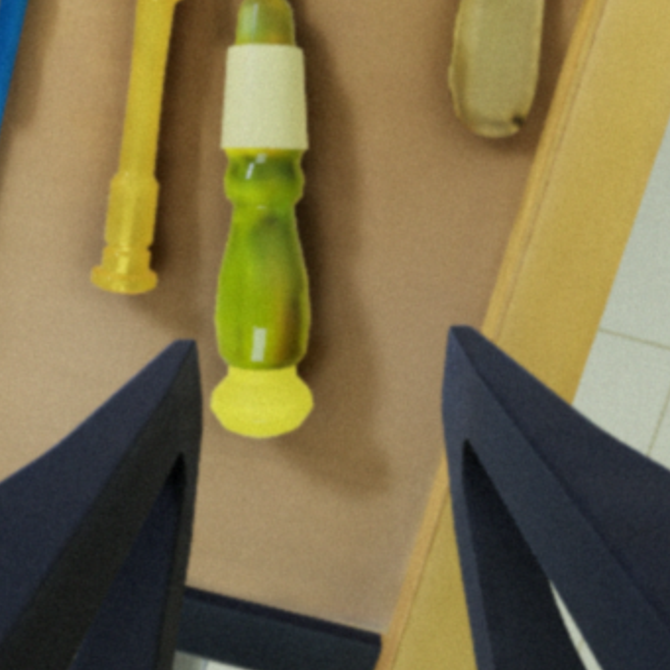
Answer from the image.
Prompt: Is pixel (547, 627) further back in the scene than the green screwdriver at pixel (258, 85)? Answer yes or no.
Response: no

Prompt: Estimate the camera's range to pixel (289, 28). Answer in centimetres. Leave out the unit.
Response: 14.3

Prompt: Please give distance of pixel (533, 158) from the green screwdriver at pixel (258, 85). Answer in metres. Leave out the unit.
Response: 0.060

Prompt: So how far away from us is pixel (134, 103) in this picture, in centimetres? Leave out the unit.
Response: 14.5

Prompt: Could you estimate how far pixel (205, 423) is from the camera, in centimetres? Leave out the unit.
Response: 17.6

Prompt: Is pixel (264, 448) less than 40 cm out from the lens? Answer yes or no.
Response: yes

